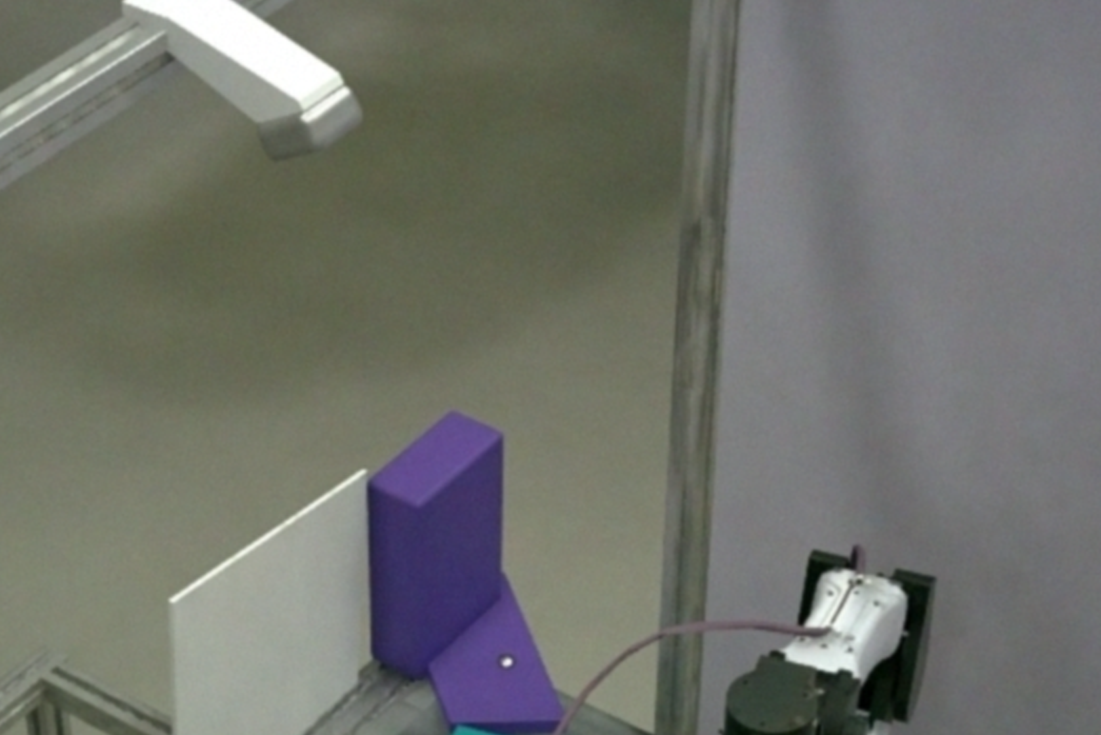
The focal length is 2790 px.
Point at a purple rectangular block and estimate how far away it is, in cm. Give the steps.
Pixel: (409, 508)
Edges: (434, 425), (434, 658)
Size in pixels = 658 - 425 = 233 px
Physical size ≈ 21.5 cm
Depth = focal length * physical size / size in pixels = 2790 * 21.5 / 233 = 257.4 cm
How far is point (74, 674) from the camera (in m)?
2.552
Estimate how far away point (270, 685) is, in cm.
240.6
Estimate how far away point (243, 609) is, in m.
2.322
